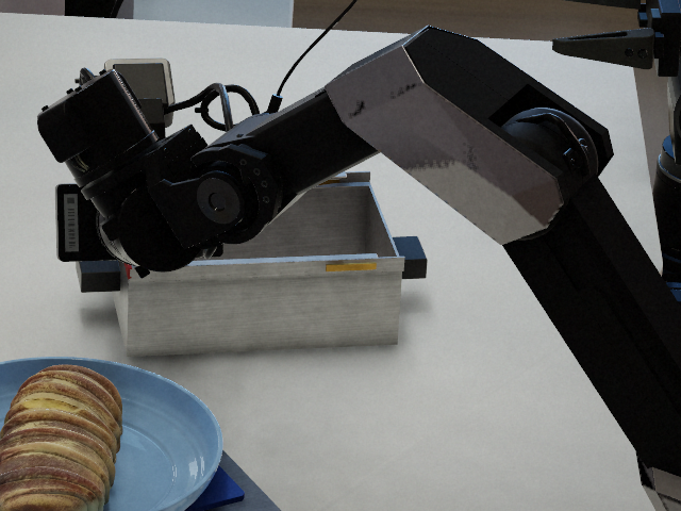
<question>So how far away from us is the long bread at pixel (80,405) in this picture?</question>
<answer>1.94 m</answer>
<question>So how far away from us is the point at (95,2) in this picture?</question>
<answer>3.15 m</answer>
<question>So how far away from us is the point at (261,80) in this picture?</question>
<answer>2.63 m</answer>
